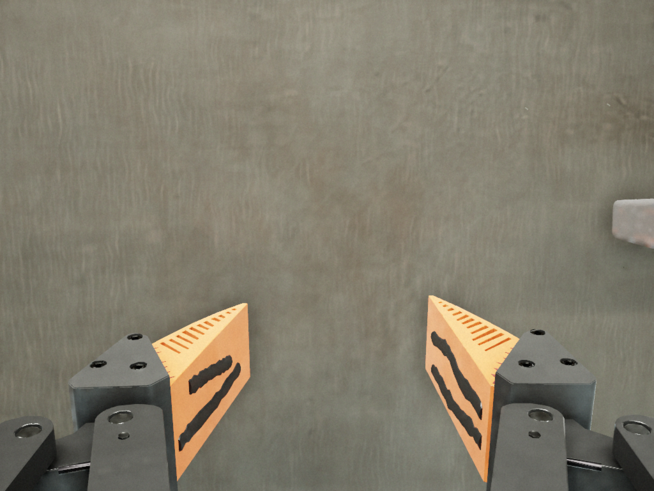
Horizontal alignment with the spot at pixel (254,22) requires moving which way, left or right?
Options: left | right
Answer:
left
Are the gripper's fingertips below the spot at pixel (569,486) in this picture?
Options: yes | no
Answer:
no
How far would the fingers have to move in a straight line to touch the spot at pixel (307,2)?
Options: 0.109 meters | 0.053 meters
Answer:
0.109 meters
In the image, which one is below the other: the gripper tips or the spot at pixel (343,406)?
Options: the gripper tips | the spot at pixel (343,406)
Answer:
the spot at pixel (343,406)
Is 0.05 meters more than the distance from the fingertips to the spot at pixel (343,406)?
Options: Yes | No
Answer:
Yes
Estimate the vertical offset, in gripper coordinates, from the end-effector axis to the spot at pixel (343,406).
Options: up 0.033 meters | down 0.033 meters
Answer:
down 0.033 meters
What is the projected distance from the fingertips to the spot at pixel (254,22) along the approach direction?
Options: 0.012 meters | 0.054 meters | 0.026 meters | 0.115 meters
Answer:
0.026 meters
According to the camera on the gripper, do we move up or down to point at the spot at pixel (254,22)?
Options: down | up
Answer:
up
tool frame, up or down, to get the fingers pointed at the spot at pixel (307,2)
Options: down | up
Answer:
up
